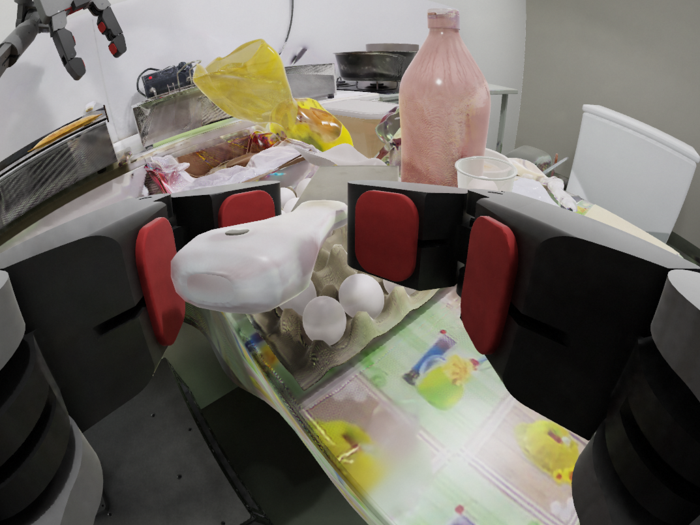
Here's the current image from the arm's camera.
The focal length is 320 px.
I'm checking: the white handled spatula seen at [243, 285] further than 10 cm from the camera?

nope

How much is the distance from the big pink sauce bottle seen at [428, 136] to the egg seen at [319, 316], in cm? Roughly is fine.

28 cm

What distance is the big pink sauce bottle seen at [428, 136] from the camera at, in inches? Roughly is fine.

15 in

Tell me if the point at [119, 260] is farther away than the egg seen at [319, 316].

nope

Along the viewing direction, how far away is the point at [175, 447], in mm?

548 mm

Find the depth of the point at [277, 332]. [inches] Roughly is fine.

11 in

